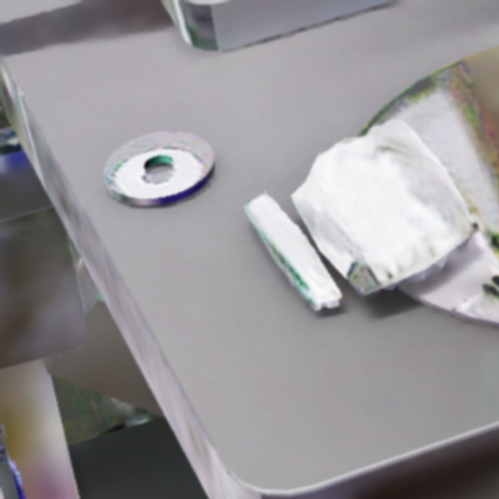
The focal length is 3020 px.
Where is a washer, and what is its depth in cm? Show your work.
Pixel: (133, 187)
Opposite edges: (106, 181), (214, 154)
Size in pixels = sqrt((214 - 106)^2 + (181 - 154)^2) = 111 px
Real size ≈ 2.5 cm
Distance = focal length * real size / size in pixels = 3020 * 2.5 / 111 = 68.0 cm
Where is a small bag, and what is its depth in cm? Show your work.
Pixel: (396, 229)
Opposite edges: (318, 248), (446, 171)
Size in pixels = sqrt((446 - 318)^2 + (248 - 171)^2) = 149 px
Real size ≈ 3.2 cm
Distance = focal length * real size / size in pixels = 3020 * 3.2 / 149 = 64.9 cm
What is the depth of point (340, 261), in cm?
63.1
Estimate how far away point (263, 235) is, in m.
0.646
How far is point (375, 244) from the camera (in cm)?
62.9
